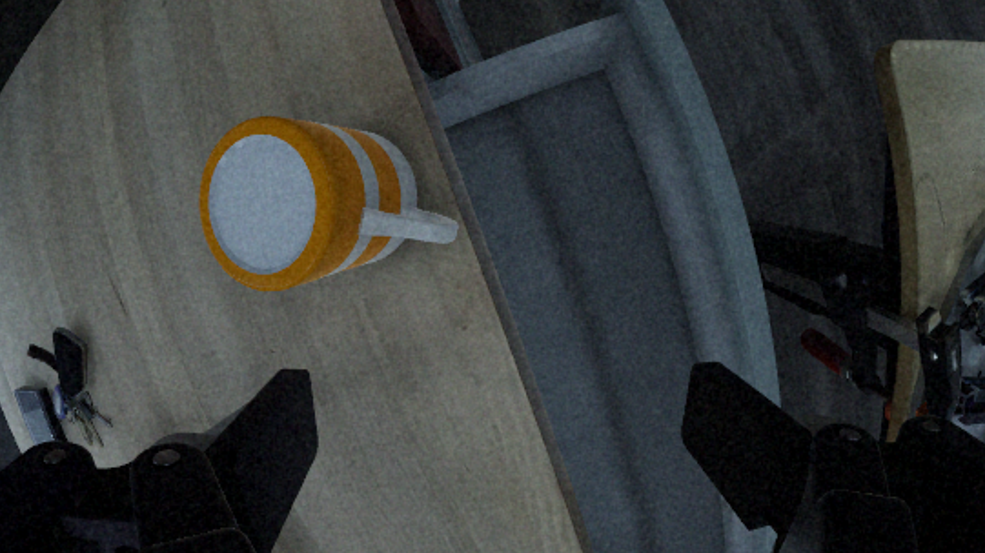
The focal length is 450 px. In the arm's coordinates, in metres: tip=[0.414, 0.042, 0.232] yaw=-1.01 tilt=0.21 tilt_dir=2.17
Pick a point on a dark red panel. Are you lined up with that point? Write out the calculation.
Dark red panel: pixel (414, 17)
Where the gripper would land: (542, 248)
Error right in the picture ≈ -0.073 m
Error up in the picture ≈ 0.157 m
Picture right, in the arm's axes = (cos(yaw), sin(yaw)) = (cos(-1.01), sin(-1.01)) = (0.532, -0.847)
Picture up, in the arm's axes = (-sin(yaw), cos(yaw)) = (0.847, 0.532)
Move = error right × picture right + error up × picture up = -0.073 × (0.532, -0.847) + 0.157 × (0.847, 0.532) = (0.094, 0.145) m
New position = tip + move = (0.414, 0.042) + (0.094, 0.145) = (0.508, 0.187) m
Length of the move = √(0.094² + 0.145²) = 0.173 m
Lined up (within 0.02 m)? 0.173 ≥ 0.02, so no
